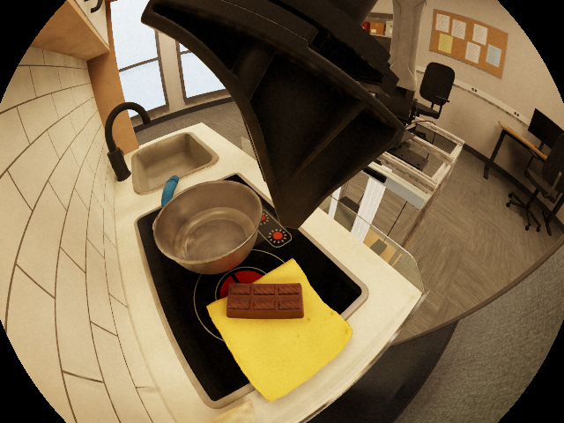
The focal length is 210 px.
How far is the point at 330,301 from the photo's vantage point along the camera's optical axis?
18.6 centimetres

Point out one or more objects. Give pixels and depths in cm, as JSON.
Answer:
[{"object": "yellow cloth", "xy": [251, 343], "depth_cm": 15.1}, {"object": "brown chocolate bar", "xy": [245, 307], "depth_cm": 16.3}, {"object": "spoon", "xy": [167, 193], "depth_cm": 28.2}, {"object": "metal pot", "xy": [204, 226], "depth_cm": 25.5}]

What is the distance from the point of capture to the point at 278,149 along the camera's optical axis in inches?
3.31

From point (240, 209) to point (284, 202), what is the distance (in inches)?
6.51

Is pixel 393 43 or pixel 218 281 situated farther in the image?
pixel 393 43

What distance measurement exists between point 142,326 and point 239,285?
0.120 metres

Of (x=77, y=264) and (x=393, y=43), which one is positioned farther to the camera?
(x=393, y=43)

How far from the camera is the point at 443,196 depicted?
1412 mm

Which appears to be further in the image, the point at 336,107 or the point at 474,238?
the point at 474,238

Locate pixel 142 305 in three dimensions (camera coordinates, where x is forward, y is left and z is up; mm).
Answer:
(175, 153, -103)

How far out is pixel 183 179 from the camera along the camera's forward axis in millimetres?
341

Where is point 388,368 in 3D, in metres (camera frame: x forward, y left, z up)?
(0.357, -0.258, -0.382)

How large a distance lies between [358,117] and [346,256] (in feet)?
0.593

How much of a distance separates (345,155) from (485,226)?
1.977m

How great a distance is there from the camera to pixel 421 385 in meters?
0.194

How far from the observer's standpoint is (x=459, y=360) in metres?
0.165

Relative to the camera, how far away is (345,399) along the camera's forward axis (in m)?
0.359

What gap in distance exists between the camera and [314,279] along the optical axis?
0.205 m
